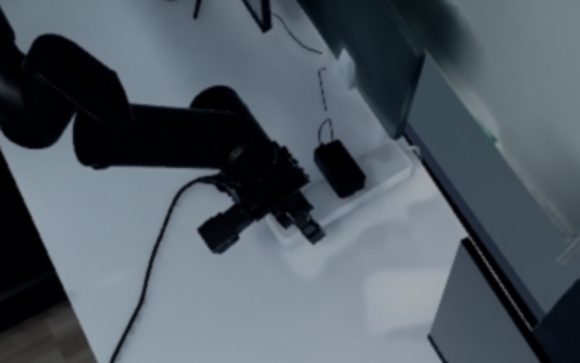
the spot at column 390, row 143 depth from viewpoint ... 5.1 ft
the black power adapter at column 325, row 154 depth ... 4.9 ft
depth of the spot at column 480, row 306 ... 3.4 ft
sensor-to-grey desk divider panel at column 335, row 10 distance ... 5.1 ft
